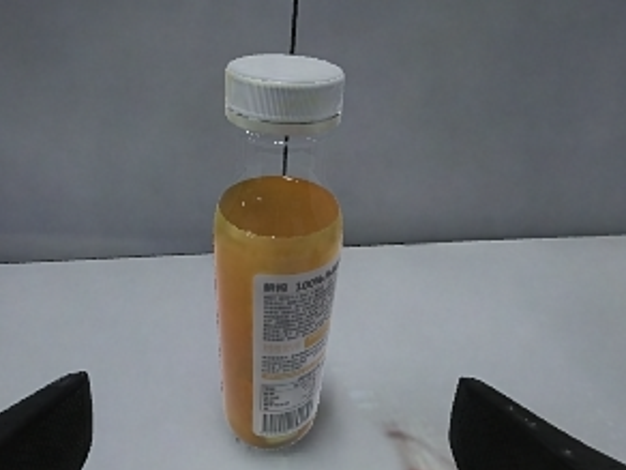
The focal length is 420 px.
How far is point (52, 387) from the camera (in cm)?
10.1
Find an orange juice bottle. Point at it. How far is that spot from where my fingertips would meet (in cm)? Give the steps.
Where the fingertips would meet: at (274, 405), depth ≈ 11.7 cm
Orange juice bottle: at (303, 235), depth ≈ 14.6 cm
Forward = object depth − fingertip depth = 14.6 − 11.7 = 2.9 cm
Right of the fingertips ≈ 0.9 cm
Down from the fingertips ≈ -4.7 cm
Total distance = √(forward² + right² + down²) = √(2.9² + 0.9² + (-4.7)²) = 5.6 cm
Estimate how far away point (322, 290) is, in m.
0.16
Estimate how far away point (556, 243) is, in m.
0.41
